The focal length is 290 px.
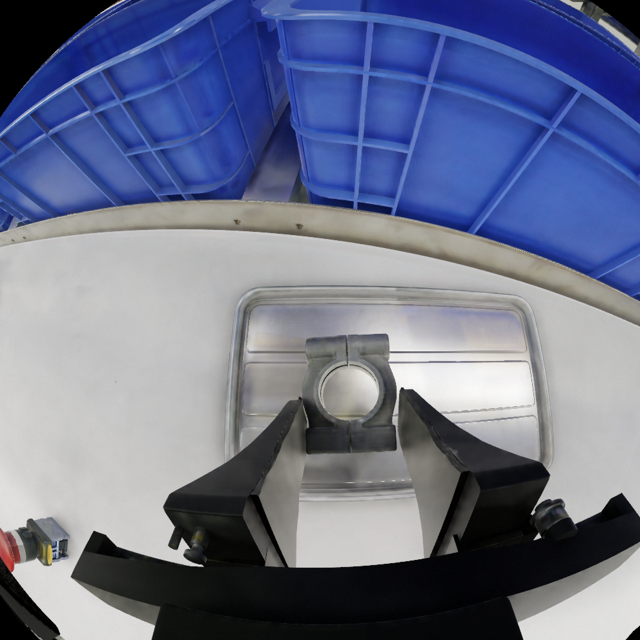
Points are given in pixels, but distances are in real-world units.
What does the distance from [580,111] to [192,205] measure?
0.28 metres

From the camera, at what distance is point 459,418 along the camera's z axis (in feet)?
0.58

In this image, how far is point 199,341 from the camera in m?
0.21

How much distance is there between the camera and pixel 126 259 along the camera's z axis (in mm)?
254

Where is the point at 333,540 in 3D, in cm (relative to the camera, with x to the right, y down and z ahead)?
(0.5, 14.1, 15.2)

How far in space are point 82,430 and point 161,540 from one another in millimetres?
118

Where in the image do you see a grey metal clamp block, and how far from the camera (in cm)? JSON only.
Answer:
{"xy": [363, 353], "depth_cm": 12.4}

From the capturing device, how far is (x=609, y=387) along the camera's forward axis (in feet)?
0.57

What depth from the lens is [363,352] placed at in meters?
0.12

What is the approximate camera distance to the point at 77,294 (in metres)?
0.24

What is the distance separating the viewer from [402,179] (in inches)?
6.64

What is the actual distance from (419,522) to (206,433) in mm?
158

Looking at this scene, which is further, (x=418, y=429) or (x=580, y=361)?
(x=580, y=361)

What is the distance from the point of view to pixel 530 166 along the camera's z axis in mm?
125

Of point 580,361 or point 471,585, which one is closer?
point 471,585

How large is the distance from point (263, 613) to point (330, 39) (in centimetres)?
17.8

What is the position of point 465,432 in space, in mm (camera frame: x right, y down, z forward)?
(42, 32, 74)

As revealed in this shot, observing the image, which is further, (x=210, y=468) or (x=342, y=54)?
(x=210, y=468)
